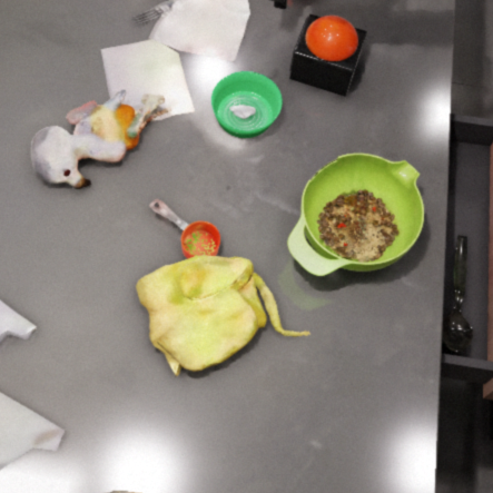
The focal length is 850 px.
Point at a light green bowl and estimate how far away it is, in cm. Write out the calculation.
Position in the image: (406, 194)
Edge pixels: (299, 218), (423, 206)
Span in pixels = √((423 − 299)² + (218 − 206)²) = 125 px
Physical span ≈ 19.5 cm
Depth = focal length × physical span / span in pixels = 850 × 19.5 / 125 = 132.6 cm
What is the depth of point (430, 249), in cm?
136.4
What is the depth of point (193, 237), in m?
1.355
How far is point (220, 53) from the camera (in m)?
1.525
